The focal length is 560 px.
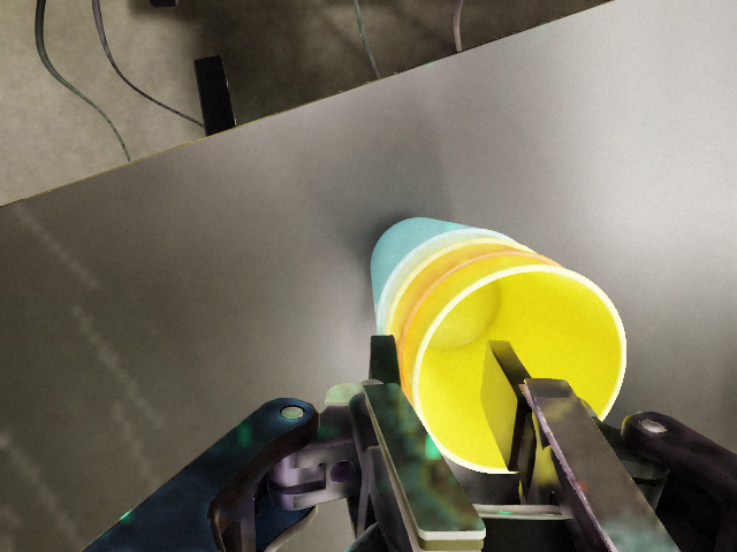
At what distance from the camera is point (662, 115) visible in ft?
1.066

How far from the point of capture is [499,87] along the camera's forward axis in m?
0.304

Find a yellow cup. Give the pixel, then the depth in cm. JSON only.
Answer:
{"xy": [394, 289], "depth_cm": 22.6}

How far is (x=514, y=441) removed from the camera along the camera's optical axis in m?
0.141

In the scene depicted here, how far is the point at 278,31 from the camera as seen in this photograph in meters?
0.943

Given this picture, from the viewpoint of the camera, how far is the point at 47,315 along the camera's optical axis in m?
0.298

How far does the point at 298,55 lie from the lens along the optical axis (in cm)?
95.9

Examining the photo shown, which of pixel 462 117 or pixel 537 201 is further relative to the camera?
pixel 537 201

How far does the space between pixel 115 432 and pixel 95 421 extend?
0.53 inches

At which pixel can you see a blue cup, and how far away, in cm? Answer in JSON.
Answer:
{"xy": [393, 254], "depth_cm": 25.5}

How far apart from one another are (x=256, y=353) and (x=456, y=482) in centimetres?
25.2

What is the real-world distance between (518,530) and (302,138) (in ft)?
0.782

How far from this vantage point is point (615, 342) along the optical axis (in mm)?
196

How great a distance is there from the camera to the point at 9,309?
0.294 m

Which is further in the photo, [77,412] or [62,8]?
[62,8]

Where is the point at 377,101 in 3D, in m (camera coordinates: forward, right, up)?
(0.295, 0.005, 0.093)

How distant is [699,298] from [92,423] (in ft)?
1.267

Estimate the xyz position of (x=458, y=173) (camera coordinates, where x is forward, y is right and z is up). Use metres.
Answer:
(0.314, 0.051, 0.058)

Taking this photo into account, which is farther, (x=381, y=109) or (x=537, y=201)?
(x=537, y=201)
